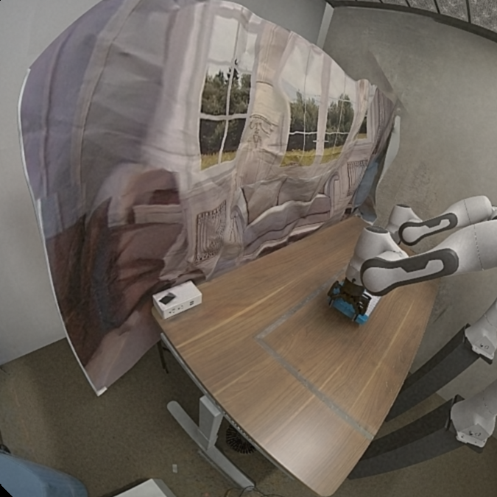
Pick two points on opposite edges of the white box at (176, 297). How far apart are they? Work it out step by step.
Real span ≈ 8.4 cm
Edges: (172, 287), (183, 312)
Span in pixels = sqrt((183 - 172)^2 + (312 - 287)^2) = 27 px
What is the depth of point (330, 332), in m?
0.785
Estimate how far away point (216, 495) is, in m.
0.760
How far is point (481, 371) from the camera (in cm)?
117.2
